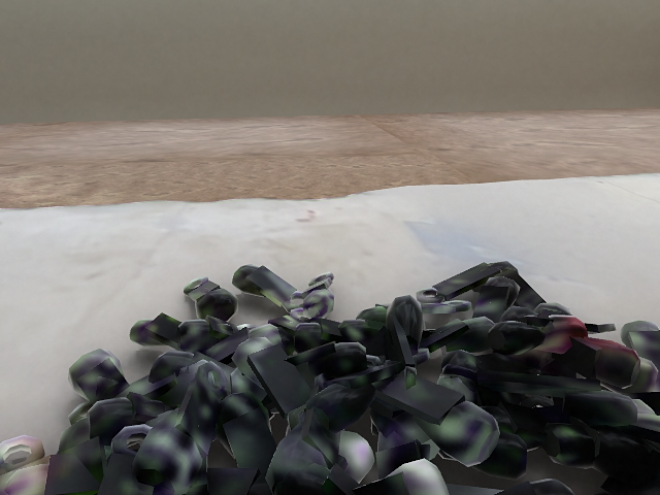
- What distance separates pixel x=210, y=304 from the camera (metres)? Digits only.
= 0.113
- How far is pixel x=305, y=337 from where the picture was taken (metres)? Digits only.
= 0.099
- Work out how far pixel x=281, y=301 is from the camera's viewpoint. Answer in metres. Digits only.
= 0.120
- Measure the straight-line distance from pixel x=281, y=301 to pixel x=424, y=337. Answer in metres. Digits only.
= 0.039
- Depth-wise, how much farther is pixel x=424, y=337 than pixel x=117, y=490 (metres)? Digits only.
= 0.043
